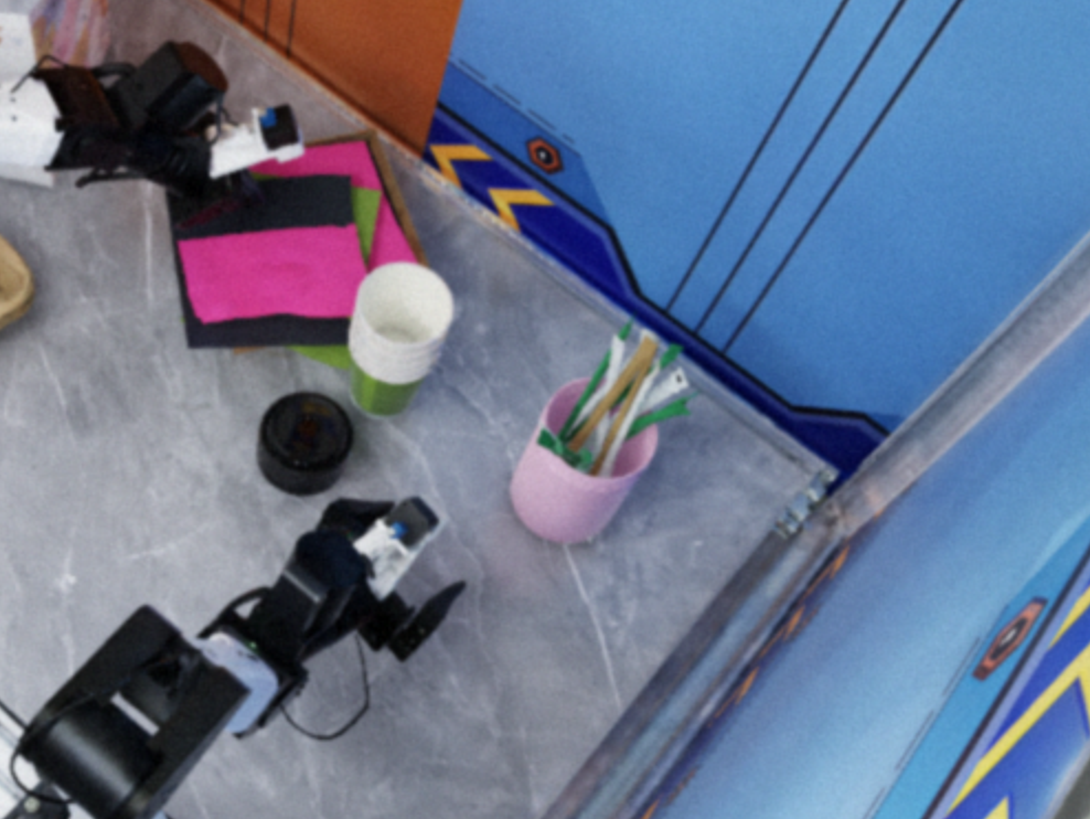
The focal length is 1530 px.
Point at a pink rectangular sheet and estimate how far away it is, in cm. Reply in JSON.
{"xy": [281, 272], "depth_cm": 151.4}
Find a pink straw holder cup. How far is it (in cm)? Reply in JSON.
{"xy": [572, 500], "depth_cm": 140.0}
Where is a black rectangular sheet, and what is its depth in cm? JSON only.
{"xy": [287, 330], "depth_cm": 149.2}
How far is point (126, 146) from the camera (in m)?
1.339
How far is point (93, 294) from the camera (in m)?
1.569
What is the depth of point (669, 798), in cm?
130.2
